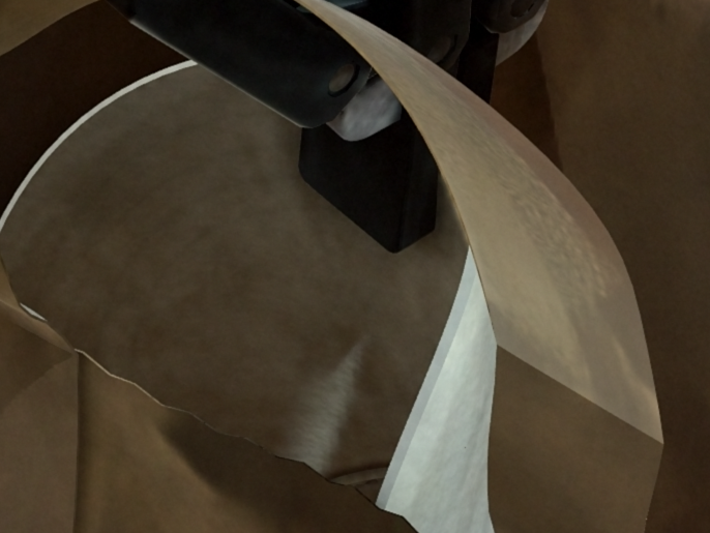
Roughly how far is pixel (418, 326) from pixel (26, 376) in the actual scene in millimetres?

approximately 90mm

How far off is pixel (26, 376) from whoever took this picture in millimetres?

approximately 516mm

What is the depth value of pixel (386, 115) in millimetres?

approximately 547mm

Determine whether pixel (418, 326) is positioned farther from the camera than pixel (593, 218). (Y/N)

Y

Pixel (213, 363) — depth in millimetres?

approximately 612mm

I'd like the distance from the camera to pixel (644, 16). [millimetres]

approximately 633mm

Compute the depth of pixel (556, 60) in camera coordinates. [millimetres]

approximately 659mm

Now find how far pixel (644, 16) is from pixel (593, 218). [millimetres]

approximately 206mm

